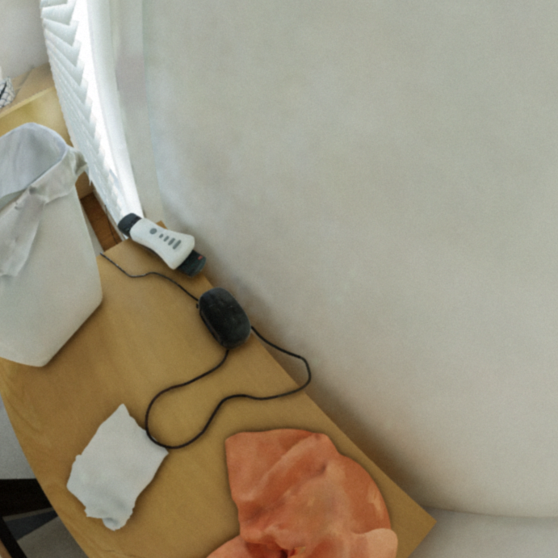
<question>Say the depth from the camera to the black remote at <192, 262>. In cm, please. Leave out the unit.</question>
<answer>52</answer>
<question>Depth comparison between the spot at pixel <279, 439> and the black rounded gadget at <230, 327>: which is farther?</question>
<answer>black rounded gadget at <230, 327></answer>
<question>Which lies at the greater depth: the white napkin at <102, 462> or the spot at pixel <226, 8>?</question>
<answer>white napkin at <102, 462></answer>
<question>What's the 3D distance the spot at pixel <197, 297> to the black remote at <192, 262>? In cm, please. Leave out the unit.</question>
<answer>6</answer>
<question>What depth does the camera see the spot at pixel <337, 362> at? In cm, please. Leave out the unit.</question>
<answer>41</answer>
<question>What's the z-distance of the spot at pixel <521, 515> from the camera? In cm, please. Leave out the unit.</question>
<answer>24</answer>
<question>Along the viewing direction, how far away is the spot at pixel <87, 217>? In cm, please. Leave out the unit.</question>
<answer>147</answer>
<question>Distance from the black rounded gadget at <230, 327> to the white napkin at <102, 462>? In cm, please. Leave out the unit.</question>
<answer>29</answer>
